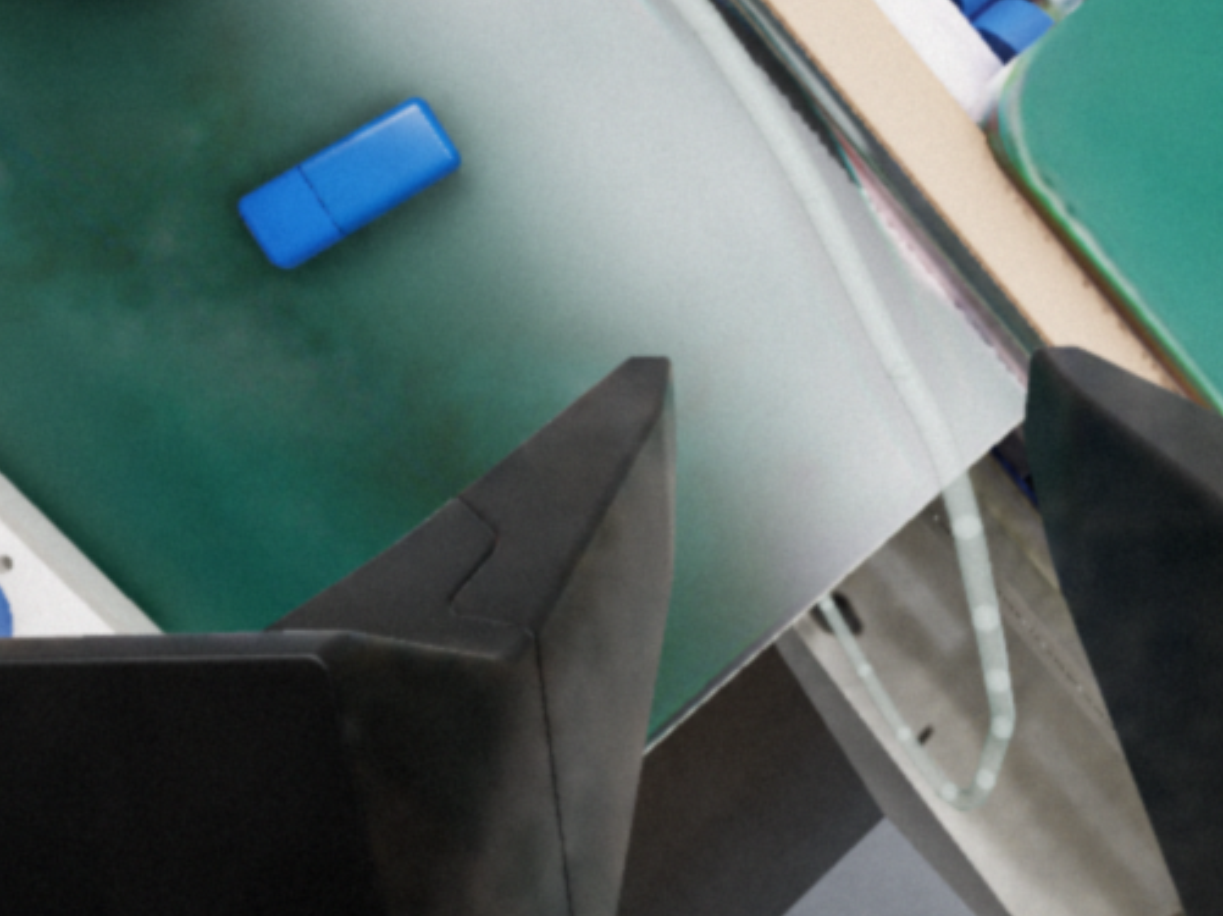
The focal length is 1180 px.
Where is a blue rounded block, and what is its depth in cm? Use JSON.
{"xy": [379, 164], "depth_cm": 32.4}
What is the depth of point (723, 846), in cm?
42.1
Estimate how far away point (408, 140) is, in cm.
32.5
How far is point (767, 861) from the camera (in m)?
0.385
